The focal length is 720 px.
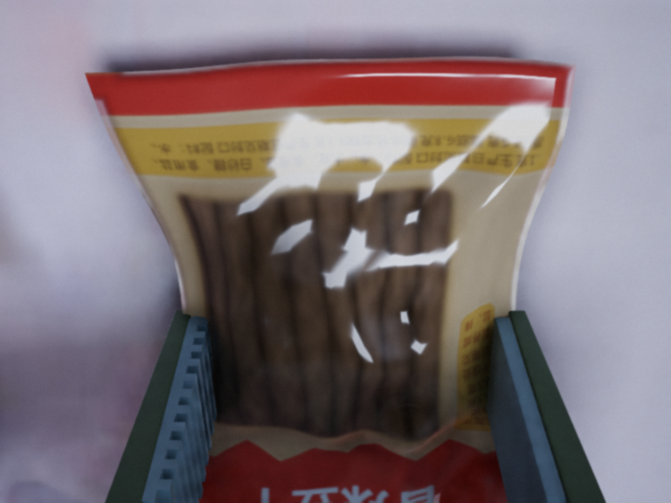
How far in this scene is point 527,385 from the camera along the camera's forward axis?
0.436ft

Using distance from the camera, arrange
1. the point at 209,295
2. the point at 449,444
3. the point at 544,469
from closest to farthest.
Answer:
1. the point at 544,469
2. the point at 209,295
3. the point at 449,444

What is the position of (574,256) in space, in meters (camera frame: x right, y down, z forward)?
(0.056, 0.001, 0.169)

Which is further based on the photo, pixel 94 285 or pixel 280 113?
pixel 94 285

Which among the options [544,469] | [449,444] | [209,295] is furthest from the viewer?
[449,444]

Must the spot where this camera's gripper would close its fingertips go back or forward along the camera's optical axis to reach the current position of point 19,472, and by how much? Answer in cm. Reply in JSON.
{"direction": "forward", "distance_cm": 3.4}

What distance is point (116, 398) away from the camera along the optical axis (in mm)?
182

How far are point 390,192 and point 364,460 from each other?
0.066 m

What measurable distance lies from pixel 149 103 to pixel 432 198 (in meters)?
0.055

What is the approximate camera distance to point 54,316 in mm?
171

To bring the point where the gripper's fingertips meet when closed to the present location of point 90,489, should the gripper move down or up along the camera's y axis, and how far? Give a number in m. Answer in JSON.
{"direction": "down", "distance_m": 0.042}

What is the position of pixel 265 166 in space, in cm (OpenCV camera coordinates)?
(-1.3, -1.6, 13.2)

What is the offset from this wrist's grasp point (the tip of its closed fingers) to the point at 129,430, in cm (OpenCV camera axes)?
(-5.6, 2.4, 3.0)

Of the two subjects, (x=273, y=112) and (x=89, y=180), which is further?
(x=89, y=180)

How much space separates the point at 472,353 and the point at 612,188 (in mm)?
51

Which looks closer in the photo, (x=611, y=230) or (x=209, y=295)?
(x=209, y=295)

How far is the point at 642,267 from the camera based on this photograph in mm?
171

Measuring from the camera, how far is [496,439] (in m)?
0.148

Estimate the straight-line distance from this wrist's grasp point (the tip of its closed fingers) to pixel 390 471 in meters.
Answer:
0.030

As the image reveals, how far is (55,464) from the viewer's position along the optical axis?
0.189 m

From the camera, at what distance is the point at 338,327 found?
0.141 m

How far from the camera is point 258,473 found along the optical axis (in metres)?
0.165

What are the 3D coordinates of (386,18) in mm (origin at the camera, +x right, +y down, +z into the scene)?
(10, -47, 144)

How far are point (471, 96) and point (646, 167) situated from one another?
5.5 cm

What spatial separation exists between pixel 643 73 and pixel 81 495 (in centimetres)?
17.5

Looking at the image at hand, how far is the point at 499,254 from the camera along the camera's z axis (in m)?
0.144

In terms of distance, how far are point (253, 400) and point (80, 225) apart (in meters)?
0.056
